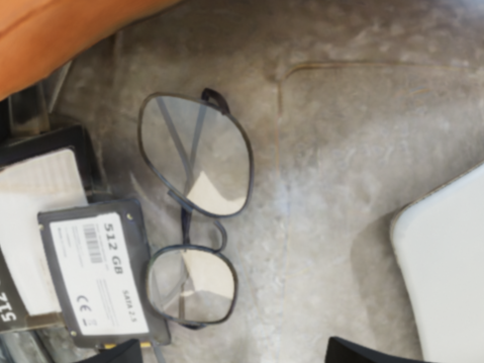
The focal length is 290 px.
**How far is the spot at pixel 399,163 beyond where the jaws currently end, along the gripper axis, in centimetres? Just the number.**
3

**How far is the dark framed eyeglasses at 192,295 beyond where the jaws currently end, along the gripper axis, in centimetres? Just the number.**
5

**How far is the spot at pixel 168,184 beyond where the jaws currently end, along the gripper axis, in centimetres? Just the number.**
5

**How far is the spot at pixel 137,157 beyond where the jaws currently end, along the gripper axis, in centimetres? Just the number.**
7

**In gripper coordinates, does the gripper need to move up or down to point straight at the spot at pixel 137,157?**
up

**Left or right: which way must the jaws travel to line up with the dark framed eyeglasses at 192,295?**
left

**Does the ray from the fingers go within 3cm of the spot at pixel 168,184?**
no

